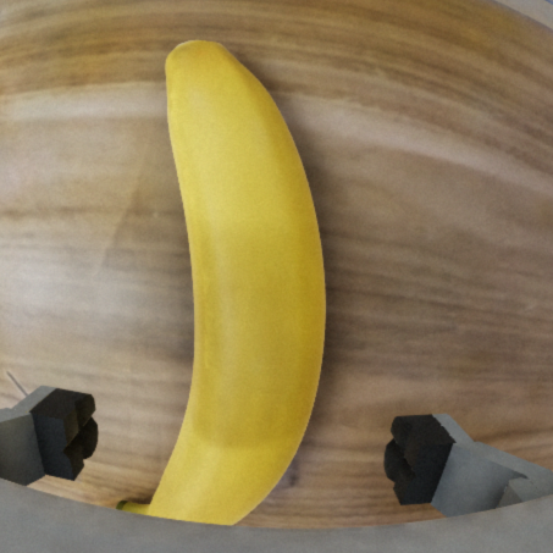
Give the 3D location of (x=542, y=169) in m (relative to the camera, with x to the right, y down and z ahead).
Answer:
(0.108, -0.044, 0.118)

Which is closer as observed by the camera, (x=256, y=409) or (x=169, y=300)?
(x=256, y=409)

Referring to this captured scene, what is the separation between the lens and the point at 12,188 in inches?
4.40

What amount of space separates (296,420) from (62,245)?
99mm

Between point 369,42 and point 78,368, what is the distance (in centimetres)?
16.1

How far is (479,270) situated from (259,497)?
110mm

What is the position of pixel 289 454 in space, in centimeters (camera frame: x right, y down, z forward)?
(0.5, 5.3, 10.1)

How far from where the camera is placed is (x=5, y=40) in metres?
0.101

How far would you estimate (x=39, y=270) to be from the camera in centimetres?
11.7

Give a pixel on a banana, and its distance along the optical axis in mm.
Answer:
(250,162), 83 mm

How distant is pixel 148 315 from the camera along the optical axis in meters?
0.121

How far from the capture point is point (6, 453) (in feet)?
0.189

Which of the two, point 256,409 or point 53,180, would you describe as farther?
point 53,180

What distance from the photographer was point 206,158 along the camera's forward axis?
0.081 meters

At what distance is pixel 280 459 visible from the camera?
0.320ft

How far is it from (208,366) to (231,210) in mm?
38

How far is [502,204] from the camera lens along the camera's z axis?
4.73 inches
